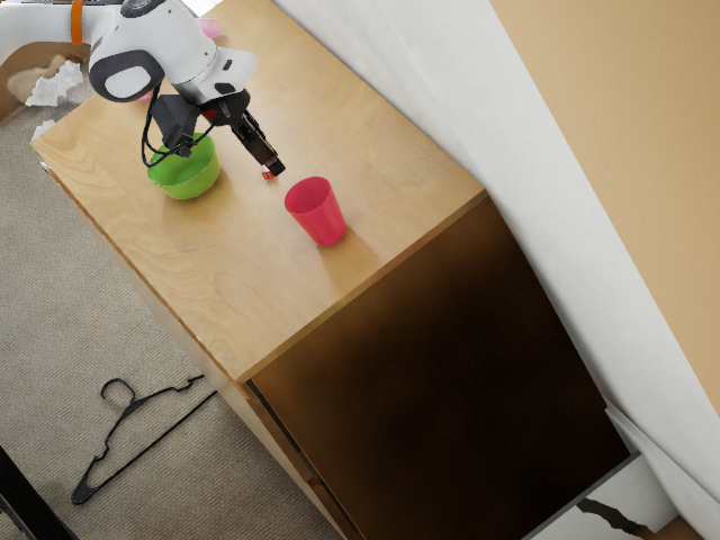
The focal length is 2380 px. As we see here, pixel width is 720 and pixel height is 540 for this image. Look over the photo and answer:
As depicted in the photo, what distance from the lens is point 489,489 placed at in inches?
153.97

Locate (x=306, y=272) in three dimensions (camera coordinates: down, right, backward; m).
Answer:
(0.004, -0.081, -3.611)

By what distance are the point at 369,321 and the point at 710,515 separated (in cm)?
64.6

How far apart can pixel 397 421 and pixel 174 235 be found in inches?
18.19

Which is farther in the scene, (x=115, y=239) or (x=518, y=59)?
(x=115, y=239)

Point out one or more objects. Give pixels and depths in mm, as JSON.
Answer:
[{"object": "crumpled white scrap", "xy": [44, 88], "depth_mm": 5466}, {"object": "red cup", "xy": [308, 206], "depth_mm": 3647}, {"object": "black hanger", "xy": [78, 495], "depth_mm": 4615}]

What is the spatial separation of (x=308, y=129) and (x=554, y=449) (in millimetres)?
668

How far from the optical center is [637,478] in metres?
3.951

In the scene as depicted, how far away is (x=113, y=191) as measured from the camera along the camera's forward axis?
12.880ft

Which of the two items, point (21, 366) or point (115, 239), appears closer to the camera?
point (115, 239)

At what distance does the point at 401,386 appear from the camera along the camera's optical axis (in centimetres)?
369.5

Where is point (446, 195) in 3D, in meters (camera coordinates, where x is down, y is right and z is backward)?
(-0.113, 0.130, -3.603)

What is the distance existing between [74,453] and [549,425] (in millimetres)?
1187

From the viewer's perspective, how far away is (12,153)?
214.42 inches

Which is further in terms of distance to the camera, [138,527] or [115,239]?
[138,527]

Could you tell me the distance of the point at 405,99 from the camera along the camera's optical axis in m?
3.646

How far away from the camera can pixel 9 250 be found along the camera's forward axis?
5214 millimetres

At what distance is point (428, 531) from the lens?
3.886 m
